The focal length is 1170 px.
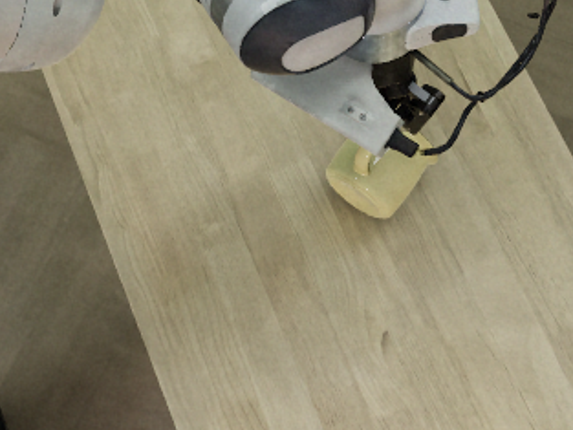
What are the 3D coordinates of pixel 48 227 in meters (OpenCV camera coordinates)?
(-0.407, 0.022, 2.033)

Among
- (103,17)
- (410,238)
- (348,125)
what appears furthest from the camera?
(103,17)

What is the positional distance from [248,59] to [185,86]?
0.473 meters

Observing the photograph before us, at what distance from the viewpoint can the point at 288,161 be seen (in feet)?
4.283

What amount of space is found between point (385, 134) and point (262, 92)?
40.2cm

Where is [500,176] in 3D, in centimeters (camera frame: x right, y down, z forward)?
(23.7, -4.3, 129.1)

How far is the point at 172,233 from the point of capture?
1280 mm

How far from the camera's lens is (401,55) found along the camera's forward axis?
0.983 meters

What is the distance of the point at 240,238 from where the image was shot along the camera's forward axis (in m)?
1.275

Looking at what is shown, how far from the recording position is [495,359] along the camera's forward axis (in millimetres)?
1217

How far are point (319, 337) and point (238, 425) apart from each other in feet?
0.405

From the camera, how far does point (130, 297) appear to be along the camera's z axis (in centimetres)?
125.5

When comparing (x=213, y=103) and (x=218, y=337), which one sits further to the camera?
(x=213, y=103)

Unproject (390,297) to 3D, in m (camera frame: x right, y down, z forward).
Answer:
(0.111, 0.088, 1.245)

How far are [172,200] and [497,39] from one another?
41.7cm

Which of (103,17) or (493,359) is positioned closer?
(493,359)

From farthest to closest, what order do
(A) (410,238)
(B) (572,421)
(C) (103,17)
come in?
1. (C) (103,17)
2. (A) (410,238)
3. (B) (572,421)

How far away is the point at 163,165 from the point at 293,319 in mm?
229

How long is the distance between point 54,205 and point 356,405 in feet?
3.244

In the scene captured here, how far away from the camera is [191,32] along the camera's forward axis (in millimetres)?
1369

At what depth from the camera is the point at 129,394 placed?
75.73 inches

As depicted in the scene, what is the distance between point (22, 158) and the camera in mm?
2082

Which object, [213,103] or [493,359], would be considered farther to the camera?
[213,103]
